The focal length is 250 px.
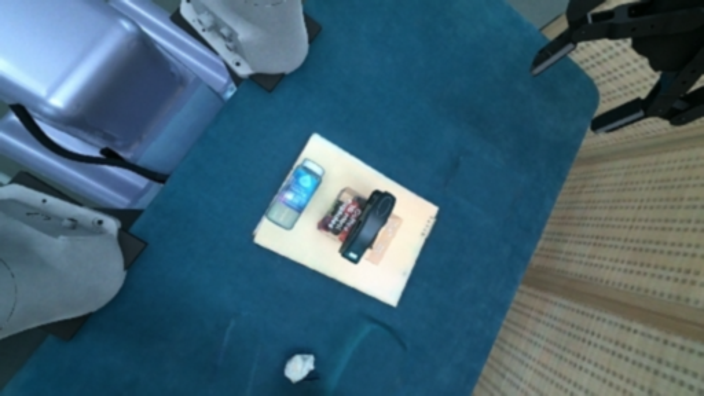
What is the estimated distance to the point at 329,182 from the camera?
1.529ft

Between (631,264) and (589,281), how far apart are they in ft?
0.320

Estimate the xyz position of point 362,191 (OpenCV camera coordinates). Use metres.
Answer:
(0.020, -0.012, 0.478)

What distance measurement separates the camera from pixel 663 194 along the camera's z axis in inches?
25.19

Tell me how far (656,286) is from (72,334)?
1.116 metres

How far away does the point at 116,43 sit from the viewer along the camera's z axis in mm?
393

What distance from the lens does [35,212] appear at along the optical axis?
35.0 centimetres

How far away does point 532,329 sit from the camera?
0.728m

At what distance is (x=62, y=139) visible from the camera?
2.239ft

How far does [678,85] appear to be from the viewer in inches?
7.75

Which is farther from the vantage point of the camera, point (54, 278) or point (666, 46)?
point (54, 278)

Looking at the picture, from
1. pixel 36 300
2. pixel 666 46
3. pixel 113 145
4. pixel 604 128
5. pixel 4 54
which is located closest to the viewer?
pixel 666 46

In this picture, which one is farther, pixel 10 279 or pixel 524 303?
pixel 524 303

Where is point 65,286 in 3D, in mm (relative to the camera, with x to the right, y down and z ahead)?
(-355, 110, 305)

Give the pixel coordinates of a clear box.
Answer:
(336, 215)

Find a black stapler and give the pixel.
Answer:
(381, 202)

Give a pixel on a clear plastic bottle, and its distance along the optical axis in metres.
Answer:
[292,206], 0.400 metres

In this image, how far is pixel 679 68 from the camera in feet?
0.634

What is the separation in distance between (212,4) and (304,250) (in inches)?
16.16

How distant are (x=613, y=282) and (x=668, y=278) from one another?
0.094 meters
